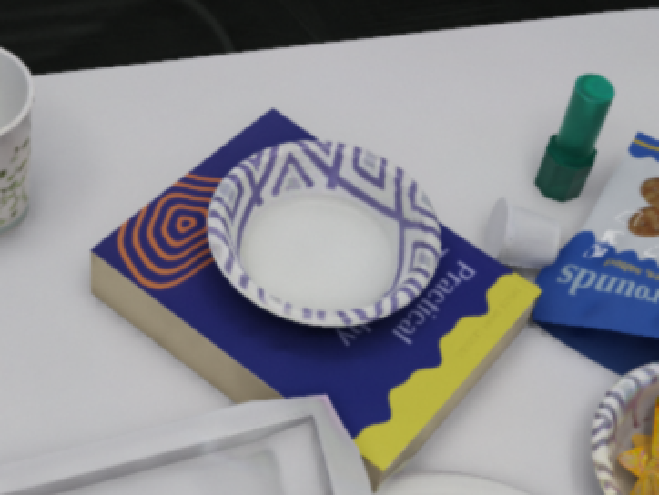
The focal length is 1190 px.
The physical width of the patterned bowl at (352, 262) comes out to 15.1 cm.
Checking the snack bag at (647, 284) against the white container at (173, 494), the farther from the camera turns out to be the snack bag.
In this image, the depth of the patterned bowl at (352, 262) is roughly 80.0 cm.
